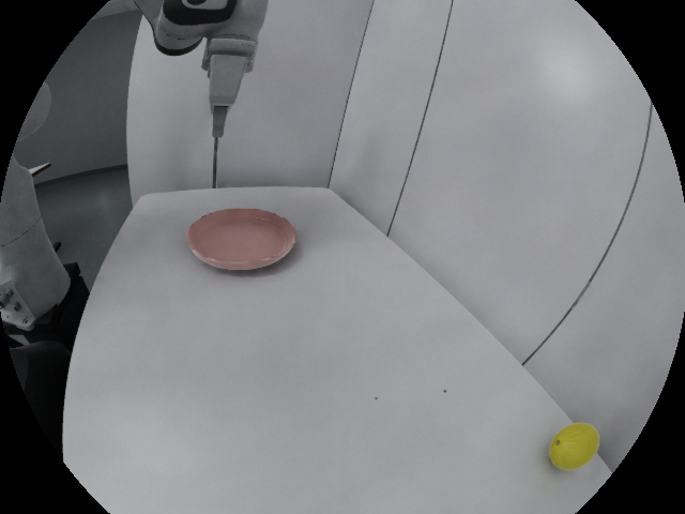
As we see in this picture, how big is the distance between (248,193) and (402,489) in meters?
0.68

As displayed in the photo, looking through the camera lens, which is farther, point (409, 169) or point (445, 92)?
point (409, 169)

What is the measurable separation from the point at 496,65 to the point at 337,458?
22.10 inches

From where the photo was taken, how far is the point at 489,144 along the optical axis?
30.2 centimetres

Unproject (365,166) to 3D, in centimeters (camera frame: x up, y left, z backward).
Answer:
(24.6, -6.3, -61.7)

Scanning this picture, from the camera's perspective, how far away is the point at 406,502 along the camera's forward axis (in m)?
0.12

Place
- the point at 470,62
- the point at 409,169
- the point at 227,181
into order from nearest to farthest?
the point at 470,62 < the point at 409,169 < the point at 227,181

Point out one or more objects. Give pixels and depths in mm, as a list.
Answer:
- pink plate (230, 229): 419 mm

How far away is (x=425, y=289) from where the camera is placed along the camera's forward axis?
0.40 metres

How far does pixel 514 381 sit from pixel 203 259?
488 millimetres

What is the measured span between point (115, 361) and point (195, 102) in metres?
0.65

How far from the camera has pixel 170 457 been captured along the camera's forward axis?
0.364 feet

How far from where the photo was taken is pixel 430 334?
0.31 metres

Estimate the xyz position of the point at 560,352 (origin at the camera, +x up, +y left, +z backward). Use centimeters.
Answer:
(-14.0, -31.8, -22.5)

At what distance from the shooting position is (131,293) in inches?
9.27

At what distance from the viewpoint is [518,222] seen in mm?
284

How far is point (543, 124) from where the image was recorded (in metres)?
0.22

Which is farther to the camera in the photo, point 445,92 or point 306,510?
point 445,92
